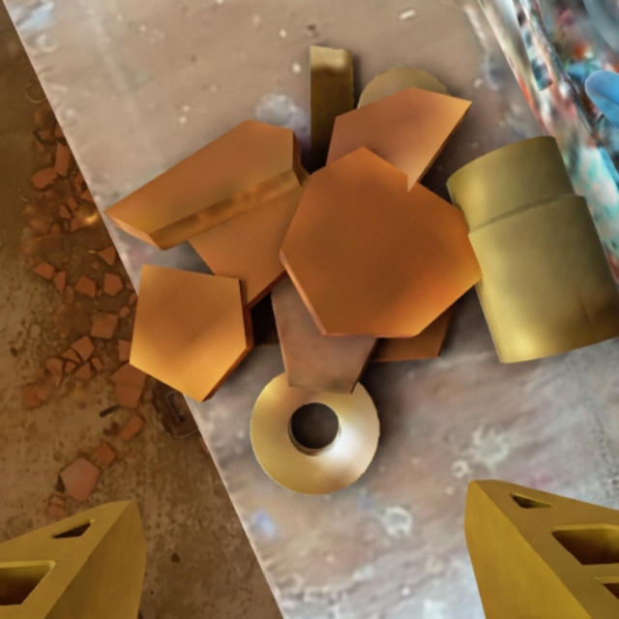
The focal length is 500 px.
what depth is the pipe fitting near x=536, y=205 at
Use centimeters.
~15.5 centimeters.
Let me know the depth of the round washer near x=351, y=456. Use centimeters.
~17.2 centimeters.
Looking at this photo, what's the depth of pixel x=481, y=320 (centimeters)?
~19.2 centimeters.
